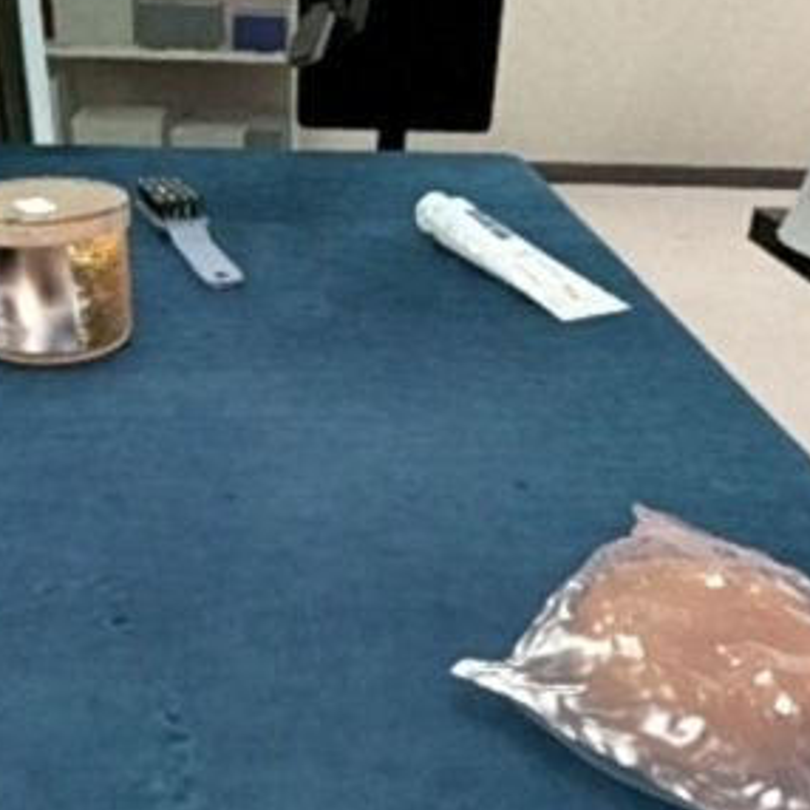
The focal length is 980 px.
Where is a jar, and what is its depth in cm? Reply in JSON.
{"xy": [80, 295], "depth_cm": 47.6}
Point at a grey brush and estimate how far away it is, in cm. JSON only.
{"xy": [168, 216], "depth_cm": 70.6}
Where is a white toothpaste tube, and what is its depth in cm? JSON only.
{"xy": [494, 244], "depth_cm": 63.9}
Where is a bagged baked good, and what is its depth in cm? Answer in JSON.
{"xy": [627, 683], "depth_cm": 25.5}
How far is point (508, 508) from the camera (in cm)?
38.0
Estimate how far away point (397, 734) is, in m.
0.271
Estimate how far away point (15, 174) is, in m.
0.853
